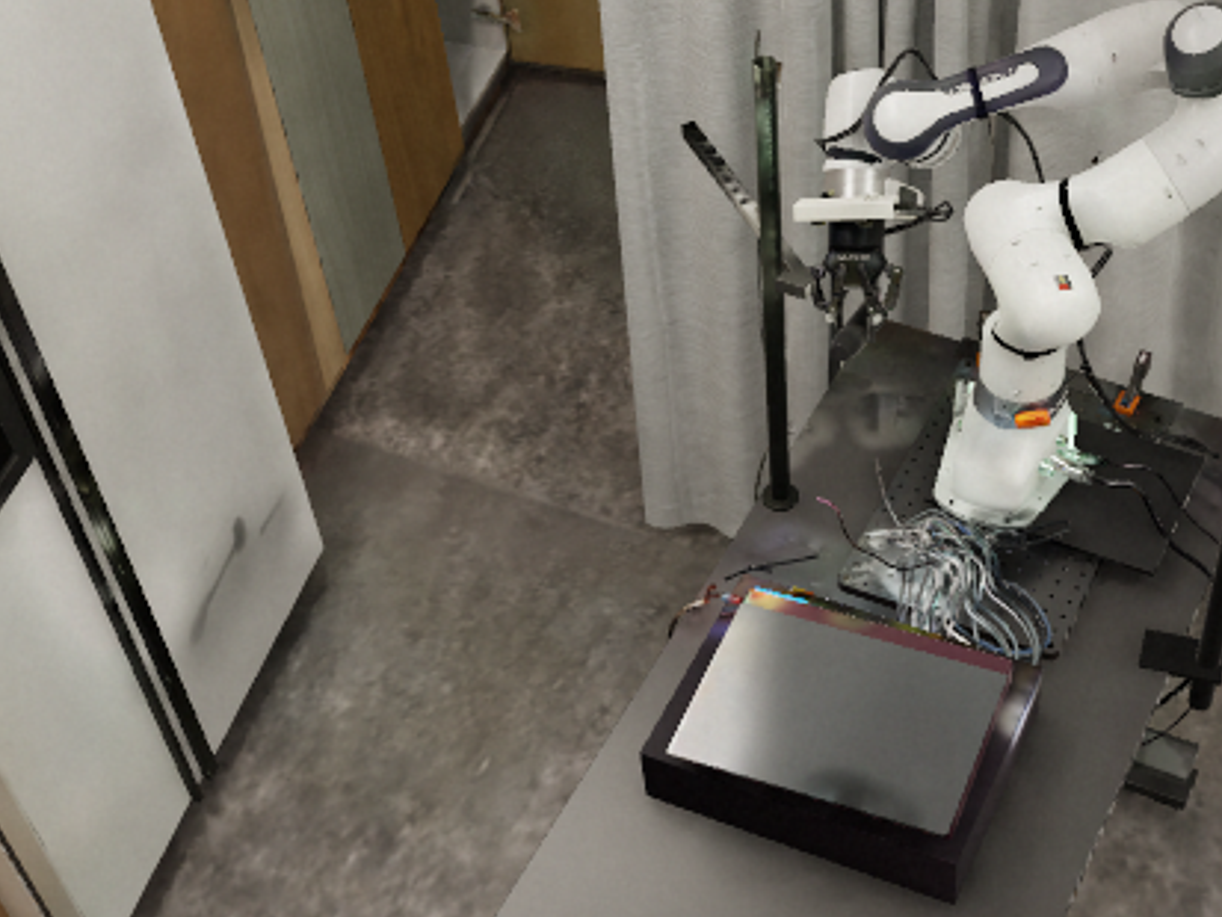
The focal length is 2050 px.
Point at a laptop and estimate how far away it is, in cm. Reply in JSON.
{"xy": [900, 746], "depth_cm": 236.0}
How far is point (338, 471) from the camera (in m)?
3.943
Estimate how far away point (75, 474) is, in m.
2.816
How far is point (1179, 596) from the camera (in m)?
2.662
